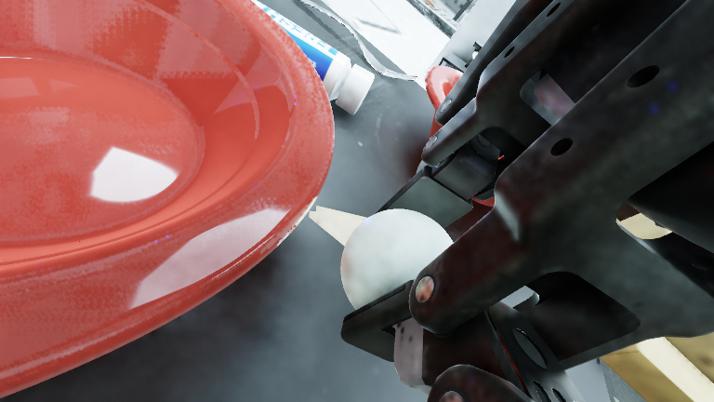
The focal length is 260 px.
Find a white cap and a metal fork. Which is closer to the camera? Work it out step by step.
White cap: at (361, 84), depth ≈ 17.9 cm
Metal fork: at (394, 74), depth ≈ 28.8 cm
Compare the depths: 17.9 < 28.8
Closer to the camera: white cap
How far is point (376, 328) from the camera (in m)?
0.065
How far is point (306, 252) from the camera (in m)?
0.121
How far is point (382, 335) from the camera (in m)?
0.067
